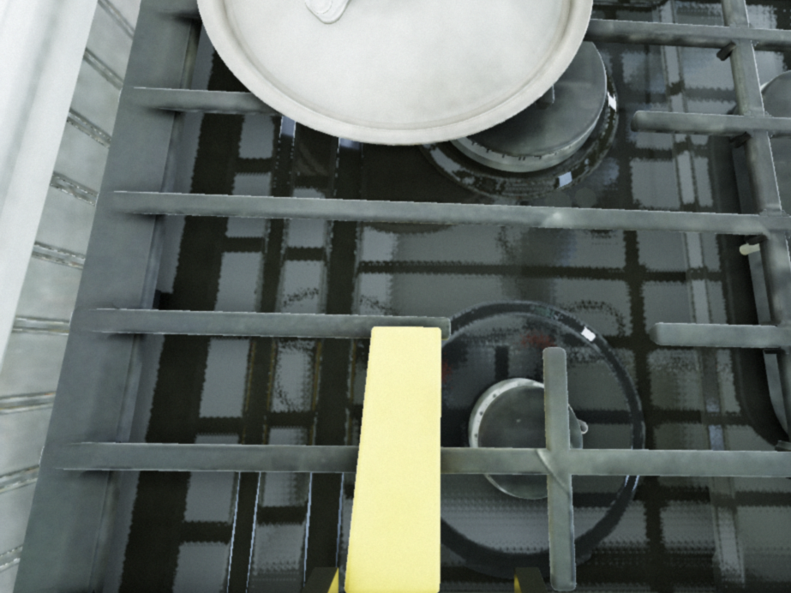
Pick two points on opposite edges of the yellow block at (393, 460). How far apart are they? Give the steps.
Physical size ≈ 2.6 cm
Edge pixels: (358, 460), (440, 461)
Size in pixels = sqrt((440 - 358)^2 + (461 - 460)^2) = 82 px
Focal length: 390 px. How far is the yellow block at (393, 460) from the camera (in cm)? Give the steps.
Distance from the camera = focal length * physical size / size in pixels = 390 * 2.6 / 82 = 12.4 cm
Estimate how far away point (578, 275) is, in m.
0.233
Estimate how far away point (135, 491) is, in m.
0.174
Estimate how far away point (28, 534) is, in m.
0.139
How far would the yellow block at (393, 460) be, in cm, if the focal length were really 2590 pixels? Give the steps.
Distance from the camera = focal length * physical size / size in pixels = 2590 * 2.6 / 82 = 82.1 cm
